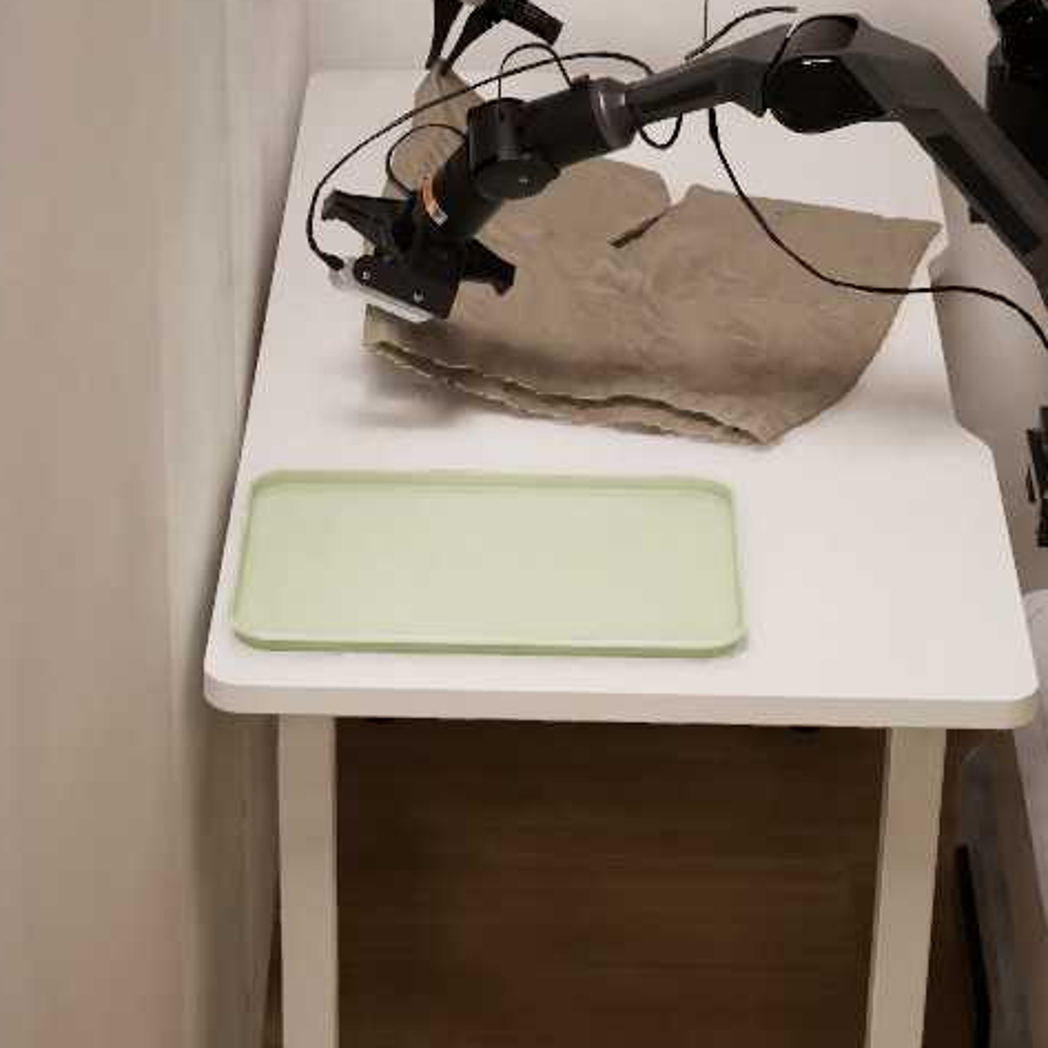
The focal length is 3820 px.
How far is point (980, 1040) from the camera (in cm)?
337.7
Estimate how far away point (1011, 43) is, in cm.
336.4
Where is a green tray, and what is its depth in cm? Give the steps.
Location: (397, 568)
Edge pixels: (237, 558), (741, 567)
Size in pixels = sqrt((741 - 237)**2 + (567 - 558)**2) = 504 px
Real size ~ 37.9 cm
Depth = focal length * real size / size in pixels = 3820 * 37.9 / 504 = 287.3 cm
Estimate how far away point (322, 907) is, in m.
2.864
